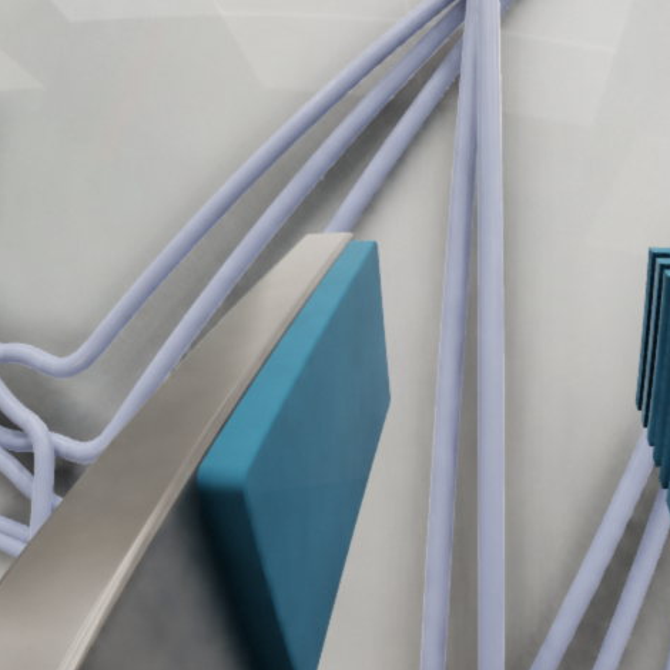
the lilac hanger at (489, 174) distance from lens ... 5 in
the spot at (630, 270) distance from lens ... 6 in
the spot at (565, 254) distance from lens ... 6 in
the spot at (214, 120) distance from lens ... 7 in
the spot at (456, 63) distance from lens ... 6 in
the spot at (425, 662) distance from lens ... 5 in
direct distance the lilac hanger at (489, 174)–the spot at (565, 254) ... 1 in
